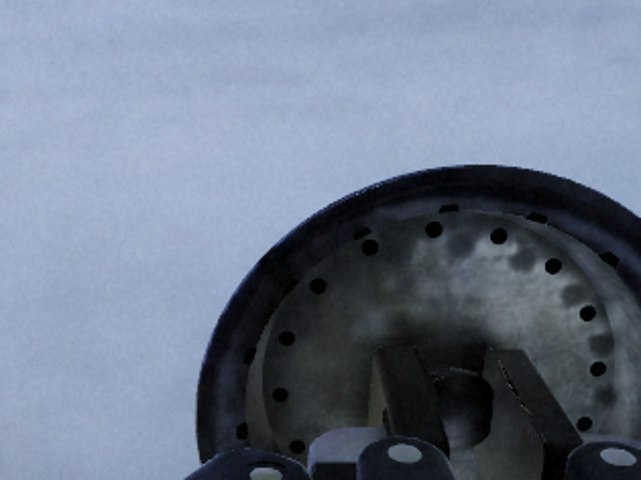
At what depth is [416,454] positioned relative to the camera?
4.77 inches

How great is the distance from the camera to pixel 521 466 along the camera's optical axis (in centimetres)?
14.2

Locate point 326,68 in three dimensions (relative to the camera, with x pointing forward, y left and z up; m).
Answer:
(0.263, -0.001, 0.046)

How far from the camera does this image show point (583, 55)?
26.5 centimetres

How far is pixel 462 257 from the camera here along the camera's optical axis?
0.164 meters

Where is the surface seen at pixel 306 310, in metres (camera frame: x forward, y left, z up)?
(0.164, 0.002, -0.012)

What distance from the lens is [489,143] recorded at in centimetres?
26.7

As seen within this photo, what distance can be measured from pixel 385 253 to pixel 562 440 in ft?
0.146

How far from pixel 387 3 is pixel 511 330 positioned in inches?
4.40

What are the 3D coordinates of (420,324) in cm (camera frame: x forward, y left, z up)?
(16.5, -1.7, -1.5)

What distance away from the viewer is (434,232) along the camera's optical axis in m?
0.162

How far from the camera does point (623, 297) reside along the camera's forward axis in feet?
0.525

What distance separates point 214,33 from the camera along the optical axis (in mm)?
253

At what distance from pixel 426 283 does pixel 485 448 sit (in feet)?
0.099

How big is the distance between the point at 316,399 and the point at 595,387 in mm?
50

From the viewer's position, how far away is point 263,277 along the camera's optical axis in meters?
0.145
